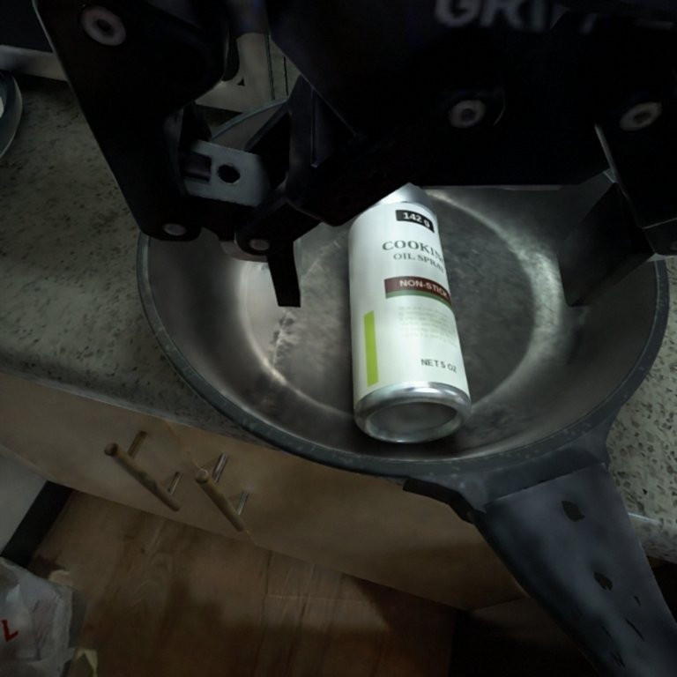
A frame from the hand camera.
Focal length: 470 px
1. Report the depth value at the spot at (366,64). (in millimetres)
~69 millimetres.
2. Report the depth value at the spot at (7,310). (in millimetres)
~290 millimetres.
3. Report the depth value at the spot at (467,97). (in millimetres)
~66 millimetres.
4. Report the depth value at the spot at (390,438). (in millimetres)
~230 millimetres.
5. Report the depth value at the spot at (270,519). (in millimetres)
~648 millimetres.
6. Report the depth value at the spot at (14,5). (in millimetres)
~334 millimetres.
